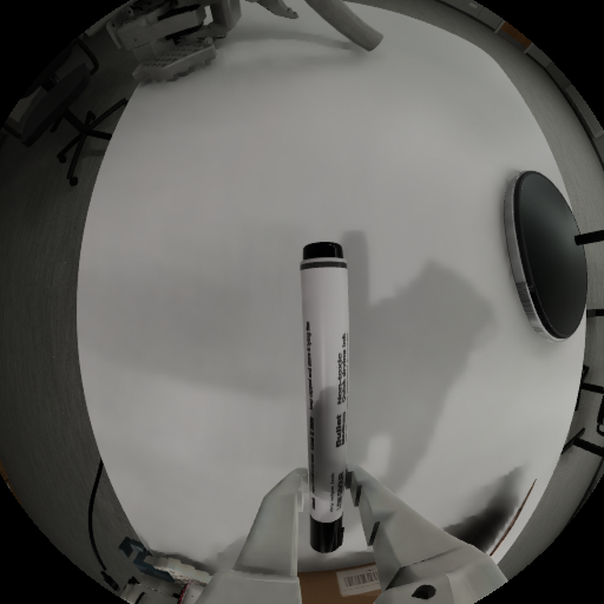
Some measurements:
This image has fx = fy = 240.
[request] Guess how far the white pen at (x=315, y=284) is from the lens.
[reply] The white pen at (x=315, y=284) sits about 72 millimetres away.
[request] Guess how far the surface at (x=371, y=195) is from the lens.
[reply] The surface at (x=371, y=195) sits about 140 millimetres away.
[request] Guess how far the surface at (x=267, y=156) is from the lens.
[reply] The surface at (x=267, y=156) sits about 138 millimetres away.
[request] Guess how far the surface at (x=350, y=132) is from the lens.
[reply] The surface at (x=350, y=132) sits about 142 millimetres away.
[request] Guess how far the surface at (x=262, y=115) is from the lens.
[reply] The surface at (x=262, y=115) sits about 139 millimetres away.
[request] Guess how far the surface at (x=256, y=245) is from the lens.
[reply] The surface at (x=256, y=245) sits about 135 millimetres away.
